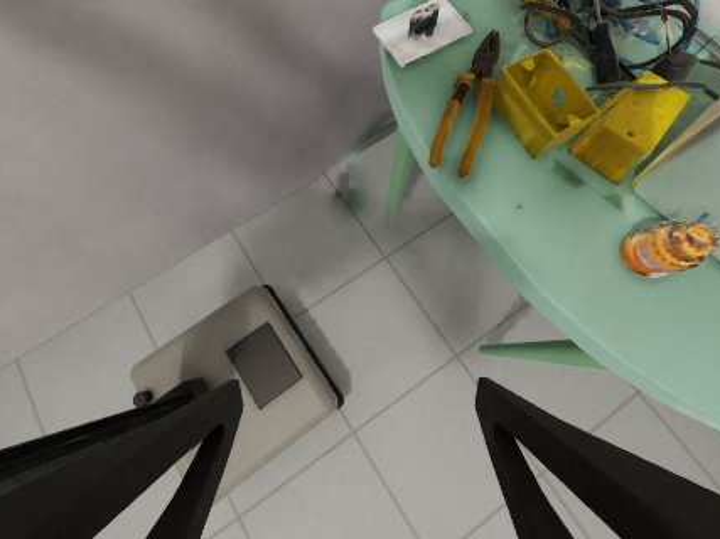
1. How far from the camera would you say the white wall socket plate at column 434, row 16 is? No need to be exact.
That's 38 cm.
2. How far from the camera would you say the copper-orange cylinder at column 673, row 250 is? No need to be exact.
That's 28 cm.
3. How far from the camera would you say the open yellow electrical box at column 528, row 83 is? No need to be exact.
That's 37 cm.
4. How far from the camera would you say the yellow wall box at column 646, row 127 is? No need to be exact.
That's 31 cm.
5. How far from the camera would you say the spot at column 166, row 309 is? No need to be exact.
That's 110 cm.
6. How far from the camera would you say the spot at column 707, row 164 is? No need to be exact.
That's 27 cm.
